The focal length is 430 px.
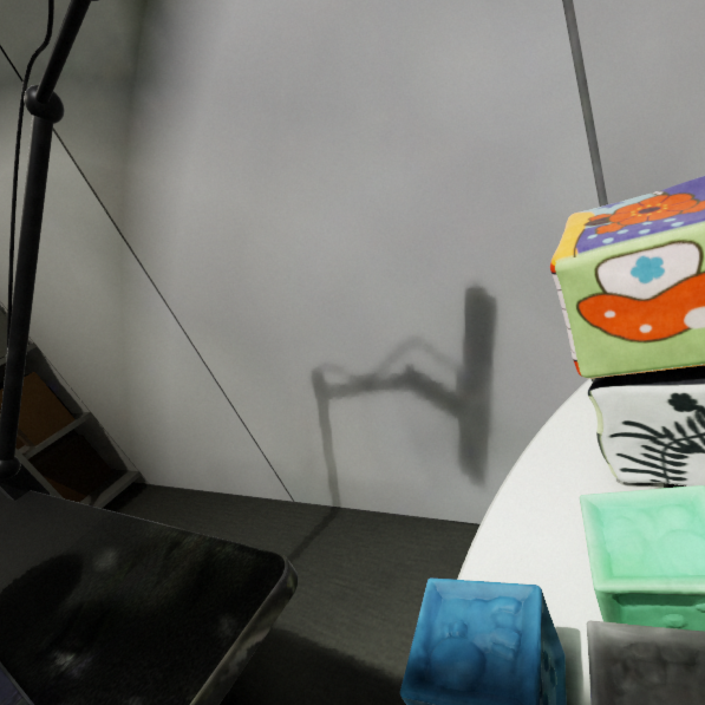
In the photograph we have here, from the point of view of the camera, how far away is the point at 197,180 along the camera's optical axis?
1.061m

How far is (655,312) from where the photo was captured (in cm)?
20.5

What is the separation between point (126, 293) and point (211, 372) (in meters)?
0.383

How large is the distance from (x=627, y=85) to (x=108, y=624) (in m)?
0.827

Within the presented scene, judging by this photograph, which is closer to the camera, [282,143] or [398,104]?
[398,104]

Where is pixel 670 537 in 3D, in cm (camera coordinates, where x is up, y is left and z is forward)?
(-8.0, -13.6, 17.4)

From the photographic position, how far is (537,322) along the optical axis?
80.9 cm

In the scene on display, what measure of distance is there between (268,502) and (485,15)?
167.3 cm

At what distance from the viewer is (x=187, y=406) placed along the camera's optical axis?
5.592 feet

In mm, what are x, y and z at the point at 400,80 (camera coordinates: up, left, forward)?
(433, -79, 729)

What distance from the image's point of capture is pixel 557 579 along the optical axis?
231 millimetres

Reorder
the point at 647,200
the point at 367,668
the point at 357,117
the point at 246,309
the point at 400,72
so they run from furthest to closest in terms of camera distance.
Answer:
the point at 246,309
the point at 367,668
the point at 357,117
the point at 400,72
the point at 647,200

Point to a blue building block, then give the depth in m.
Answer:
[514,673], 0.155 m

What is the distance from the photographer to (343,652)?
1025mm

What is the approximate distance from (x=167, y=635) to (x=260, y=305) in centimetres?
95.9

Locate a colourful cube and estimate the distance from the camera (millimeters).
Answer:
[624,285], 207 millimeters

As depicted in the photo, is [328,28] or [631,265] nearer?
[631,265]

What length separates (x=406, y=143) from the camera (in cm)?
77.2

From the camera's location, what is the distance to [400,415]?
3.680 ft
